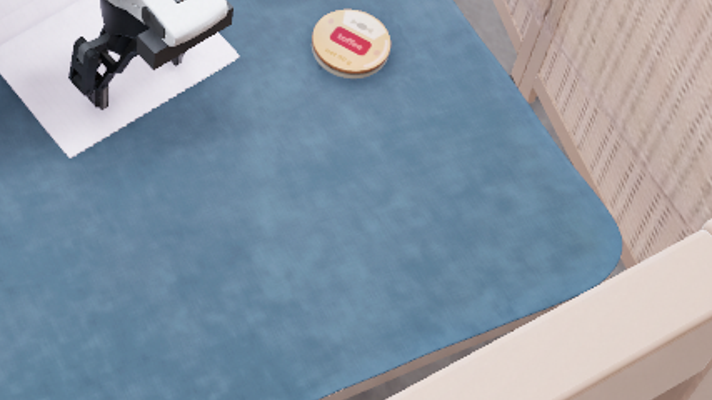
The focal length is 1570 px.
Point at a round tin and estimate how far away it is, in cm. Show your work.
Position in the image: (369, 40)
Opposite edges: (312, 41), (389, 41)
Size in pixels = 389 − 312 = 77 px
Real size ≈ 7.9 cm
Depth = focal length × real size / size in pixels = 1570 × 7.9 / 77 = 161.1 cm
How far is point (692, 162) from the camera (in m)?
1.996
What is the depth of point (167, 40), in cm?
137.3
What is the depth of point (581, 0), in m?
2.209
